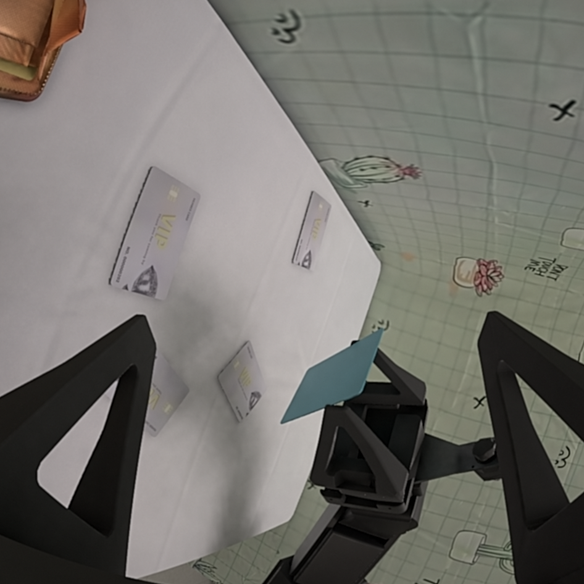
Quick check: fingertips to the teal card near (316, 386), along the approach axis, how far?
approximately 8.7 cm
need to line the fingers up with the silver card near (155, 208), which way, left or right?
left
Which is closer to the hand's fingertips, the point at (189, 112) or the point at (139, 537)?
the point at (189, 112)
Robot, how far are your fingertips from the point at (202, 182)?
approximately 22.5 cm
